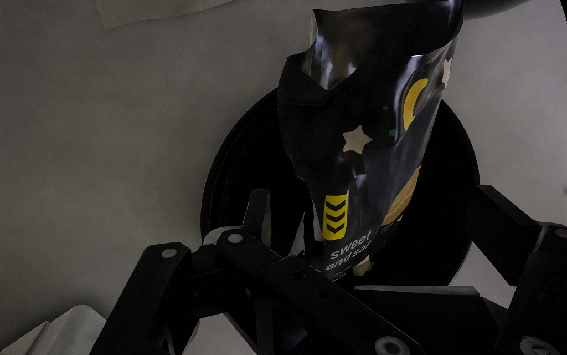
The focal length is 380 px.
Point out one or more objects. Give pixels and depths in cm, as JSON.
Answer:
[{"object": "popcorn packet", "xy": [364, 69], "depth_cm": 14.6}]

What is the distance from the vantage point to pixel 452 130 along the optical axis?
0.798 feet

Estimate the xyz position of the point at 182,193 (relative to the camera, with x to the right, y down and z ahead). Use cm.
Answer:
(-7.0, 1.1, 26.4)

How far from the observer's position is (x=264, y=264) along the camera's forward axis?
100 mm

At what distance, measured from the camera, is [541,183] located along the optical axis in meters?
0.330

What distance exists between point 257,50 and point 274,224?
0.123 meters

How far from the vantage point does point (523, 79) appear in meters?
0.305

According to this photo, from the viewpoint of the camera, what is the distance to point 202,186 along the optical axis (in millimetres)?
266

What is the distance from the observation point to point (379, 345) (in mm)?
69

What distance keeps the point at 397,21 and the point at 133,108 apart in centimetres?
16.7

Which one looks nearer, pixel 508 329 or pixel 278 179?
pixel 508 329

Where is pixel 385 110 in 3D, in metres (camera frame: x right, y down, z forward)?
(0.041, -0.027, 0.153)

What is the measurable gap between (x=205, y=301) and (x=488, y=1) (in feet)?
0.662

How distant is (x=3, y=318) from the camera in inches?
10.01

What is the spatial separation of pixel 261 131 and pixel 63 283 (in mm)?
169

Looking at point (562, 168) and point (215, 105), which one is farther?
point (562, 168)

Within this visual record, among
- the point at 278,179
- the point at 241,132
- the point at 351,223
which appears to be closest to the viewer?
the point at 351,223

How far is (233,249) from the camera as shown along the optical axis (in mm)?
108
